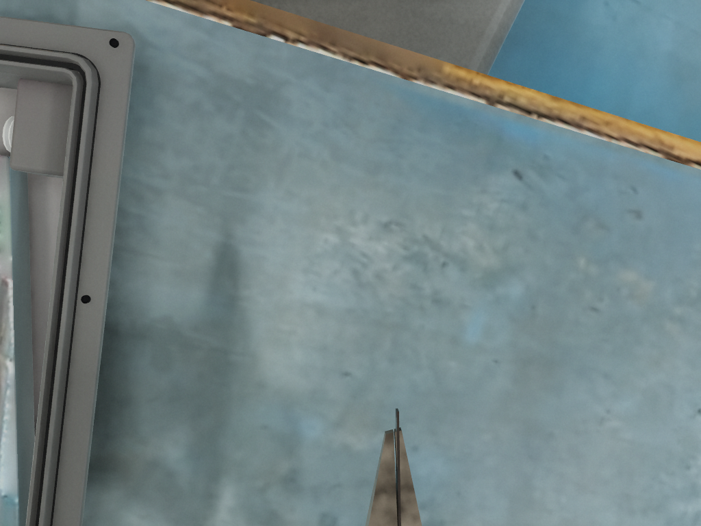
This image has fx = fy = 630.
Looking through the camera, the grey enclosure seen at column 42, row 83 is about 0.183 m away.
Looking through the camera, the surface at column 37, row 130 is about 0.183 m away.
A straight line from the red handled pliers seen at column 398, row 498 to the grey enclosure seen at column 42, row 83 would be 0.153 m long.
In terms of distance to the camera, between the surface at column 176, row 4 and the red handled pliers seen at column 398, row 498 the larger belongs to the surface at column 176, row 4.
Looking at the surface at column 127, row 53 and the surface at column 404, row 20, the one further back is the surface at column 404, row 20.
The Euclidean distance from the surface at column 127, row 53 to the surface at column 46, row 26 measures 0.023 m.
